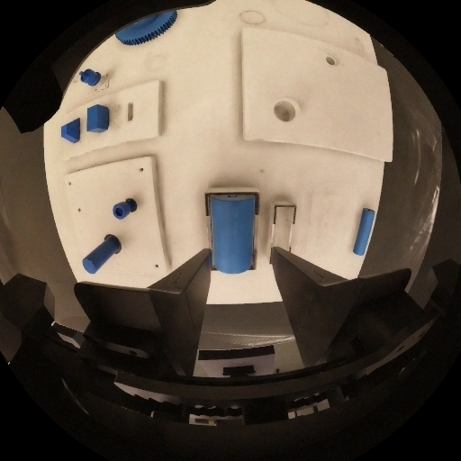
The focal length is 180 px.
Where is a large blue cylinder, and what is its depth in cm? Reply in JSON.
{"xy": [237, 258], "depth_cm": 13.1}
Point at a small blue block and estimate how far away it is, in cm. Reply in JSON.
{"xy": [71, 130], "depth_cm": 9.6}
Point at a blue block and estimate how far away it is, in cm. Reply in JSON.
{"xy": [99, 118], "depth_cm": 9.5}
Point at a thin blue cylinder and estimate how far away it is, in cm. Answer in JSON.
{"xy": [363, 224], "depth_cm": 14.7}
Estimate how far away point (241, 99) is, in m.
0.11
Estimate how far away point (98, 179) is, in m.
0.13
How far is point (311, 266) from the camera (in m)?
0.07
